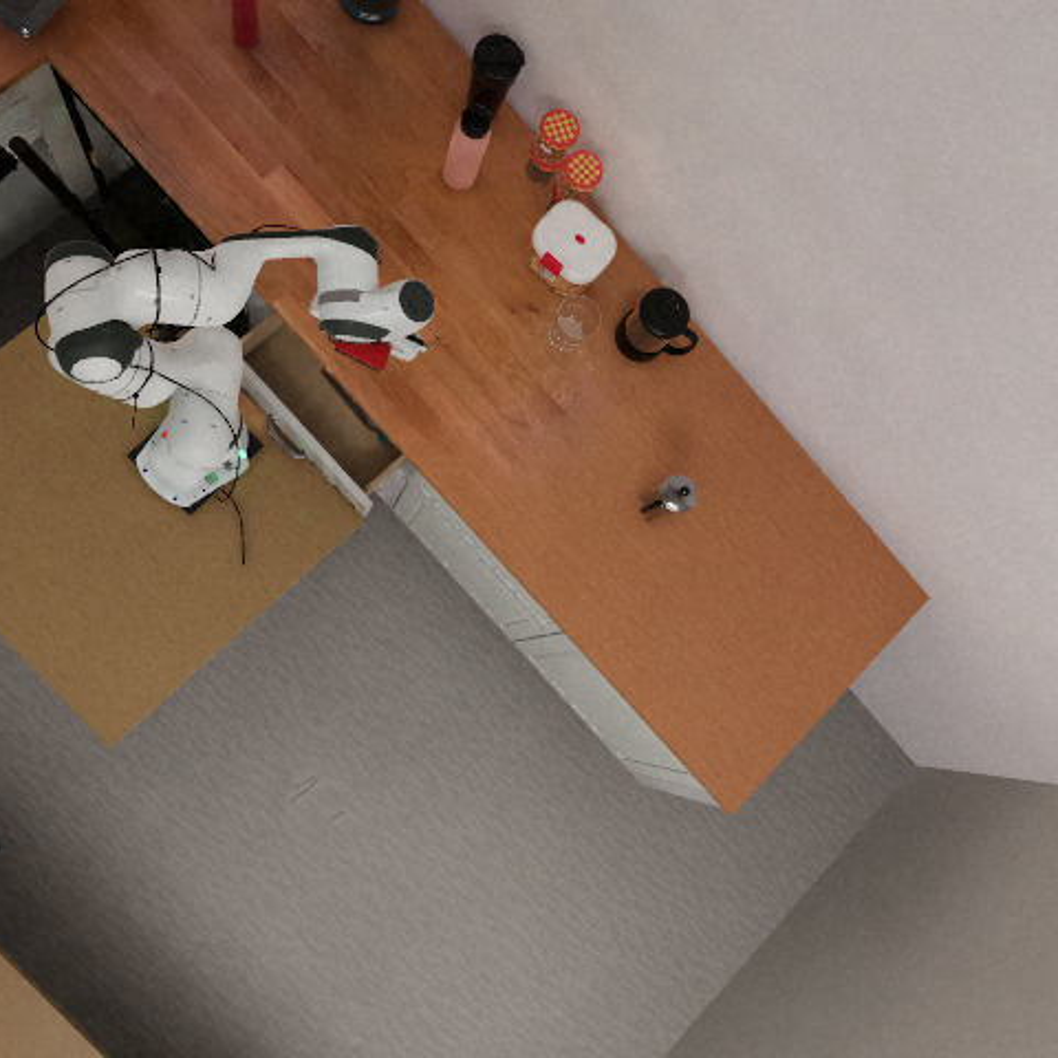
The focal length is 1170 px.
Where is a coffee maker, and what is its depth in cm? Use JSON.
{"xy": [631, 329], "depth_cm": 235.0}
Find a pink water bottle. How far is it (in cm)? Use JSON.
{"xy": [455, 170], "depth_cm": 231.8}
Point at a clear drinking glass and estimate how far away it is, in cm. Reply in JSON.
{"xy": [574, 325], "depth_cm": 240.8}
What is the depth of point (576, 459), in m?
2.38
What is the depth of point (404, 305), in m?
1.88
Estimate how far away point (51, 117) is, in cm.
245.3
